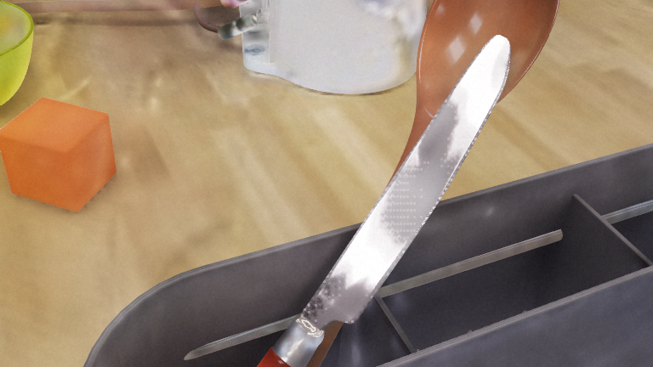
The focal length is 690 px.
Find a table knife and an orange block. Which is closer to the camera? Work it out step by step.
Table knife: pixel (474, 100), depth ≈ 21.5 cm
Orange block: pixel (44, 137), depth ≈ 43.5 cm
Compare the depths: 21.5 < 43.5
Closer: table knife
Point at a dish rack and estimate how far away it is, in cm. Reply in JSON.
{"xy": [429, 275], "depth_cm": 26.3}
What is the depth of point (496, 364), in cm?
21.9
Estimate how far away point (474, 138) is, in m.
0.21
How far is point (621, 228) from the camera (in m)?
0.31
